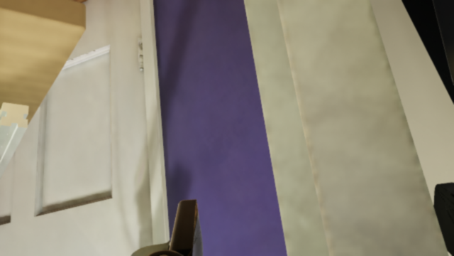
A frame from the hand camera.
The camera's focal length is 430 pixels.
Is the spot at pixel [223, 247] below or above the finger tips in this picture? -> below
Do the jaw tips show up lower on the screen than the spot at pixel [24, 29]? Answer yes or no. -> yes
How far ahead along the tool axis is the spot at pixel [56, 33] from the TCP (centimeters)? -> 20.7 cm
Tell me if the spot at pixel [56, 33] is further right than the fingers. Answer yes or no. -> no
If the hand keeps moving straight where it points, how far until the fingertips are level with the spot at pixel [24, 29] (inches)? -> 7.8 in
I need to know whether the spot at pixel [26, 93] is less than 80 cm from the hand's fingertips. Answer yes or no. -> yes
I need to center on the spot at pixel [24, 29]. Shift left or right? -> left
